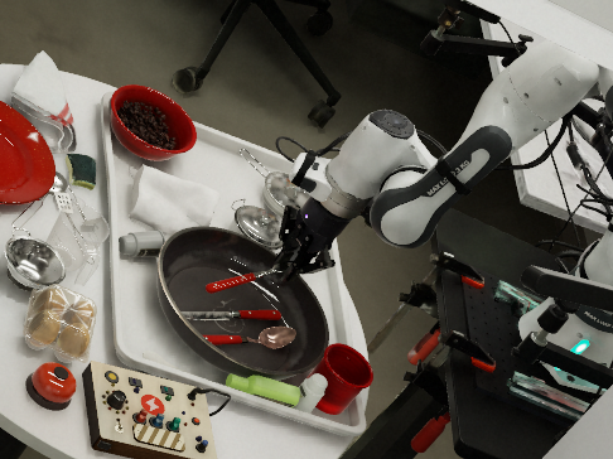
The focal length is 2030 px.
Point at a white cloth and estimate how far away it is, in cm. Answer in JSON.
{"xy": [157, 194], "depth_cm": 333.7}
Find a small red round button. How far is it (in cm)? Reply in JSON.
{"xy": [48, 381], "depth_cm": 289.6}
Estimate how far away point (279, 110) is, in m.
5.237
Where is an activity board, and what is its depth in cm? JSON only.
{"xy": [160, 423], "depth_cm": 296.6}
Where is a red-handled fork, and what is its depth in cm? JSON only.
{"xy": [228, 281], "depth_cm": 321.6}
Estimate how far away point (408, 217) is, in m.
3.031
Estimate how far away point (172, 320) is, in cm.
314.9
